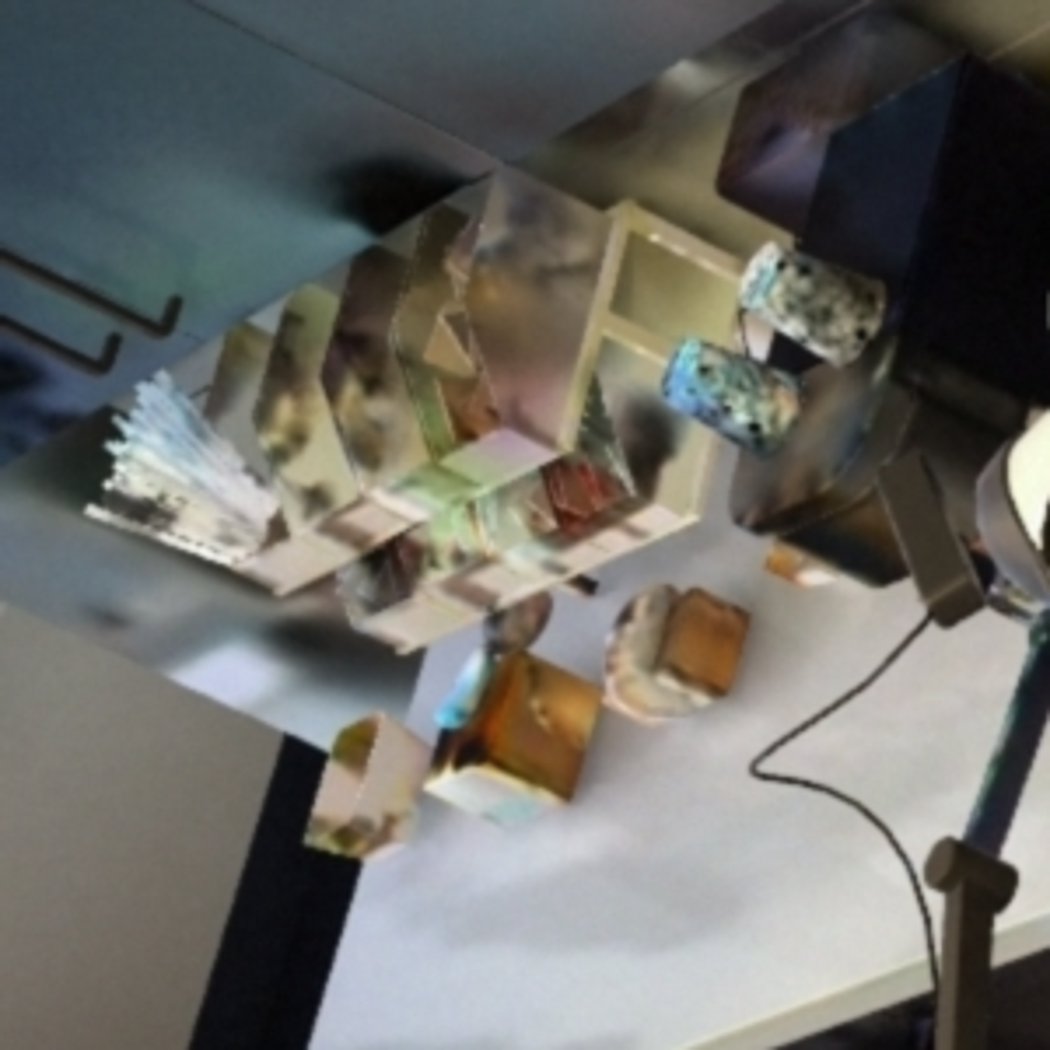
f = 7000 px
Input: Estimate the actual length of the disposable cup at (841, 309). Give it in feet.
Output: approx. 0.3 feet
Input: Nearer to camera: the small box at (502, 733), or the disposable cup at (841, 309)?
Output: the disposable cup
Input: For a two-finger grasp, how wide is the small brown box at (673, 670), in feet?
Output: approx. 0.4 feet
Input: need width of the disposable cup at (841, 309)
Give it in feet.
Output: approx. 0.2 feet
